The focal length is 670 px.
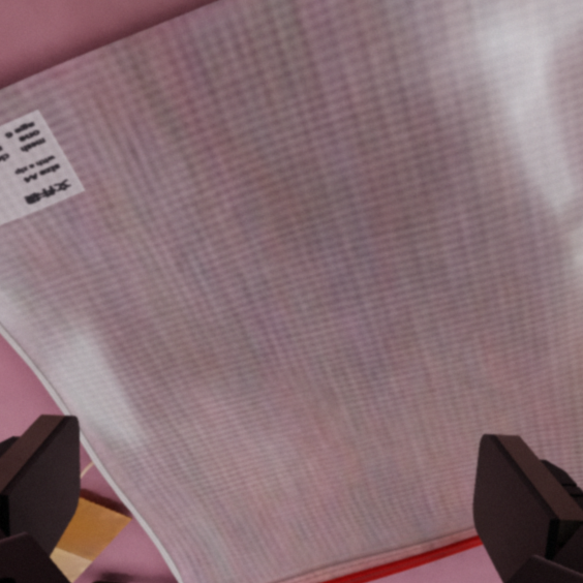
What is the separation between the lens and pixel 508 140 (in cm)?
19.1

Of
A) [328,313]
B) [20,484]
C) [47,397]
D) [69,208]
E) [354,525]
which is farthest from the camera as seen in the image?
[354,525]

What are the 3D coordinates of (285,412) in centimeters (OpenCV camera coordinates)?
(-0.2, 4.5, 25.1)

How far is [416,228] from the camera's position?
0.20 metres

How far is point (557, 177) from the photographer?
0.642 ft

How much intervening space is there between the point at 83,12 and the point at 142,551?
23.5 cm

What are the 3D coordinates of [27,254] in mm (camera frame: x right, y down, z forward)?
(-82, -11, 208)

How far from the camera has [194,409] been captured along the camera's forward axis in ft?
0.82

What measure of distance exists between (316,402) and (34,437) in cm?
13.4

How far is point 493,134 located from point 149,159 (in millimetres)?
98

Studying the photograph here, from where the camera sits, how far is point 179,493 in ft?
0.90

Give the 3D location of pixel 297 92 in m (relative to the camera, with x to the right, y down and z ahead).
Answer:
(0.002, -0.055, 0.185)

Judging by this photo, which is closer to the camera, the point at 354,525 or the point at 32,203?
the point at 32,203

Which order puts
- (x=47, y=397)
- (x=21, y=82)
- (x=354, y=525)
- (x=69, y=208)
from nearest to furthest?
(x=21, y=82)
(x=69, y=208)
(x=47, y=397)
(x=354, y=525)

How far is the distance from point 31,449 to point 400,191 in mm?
126

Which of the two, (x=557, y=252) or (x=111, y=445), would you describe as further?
(x=111, y=445)

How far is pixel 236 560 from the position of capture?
29.2cm

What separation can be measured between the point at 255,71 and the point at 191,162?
0.106 feet

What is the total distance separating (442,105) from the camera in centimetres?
18.8

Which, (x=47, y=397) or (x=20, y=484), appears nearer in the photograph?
(x=20, y=484)

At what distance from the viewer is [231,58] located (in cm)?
17.9

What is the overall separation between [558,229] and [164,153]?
0.12 metres

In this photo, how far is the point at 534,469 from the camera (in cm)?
12.4
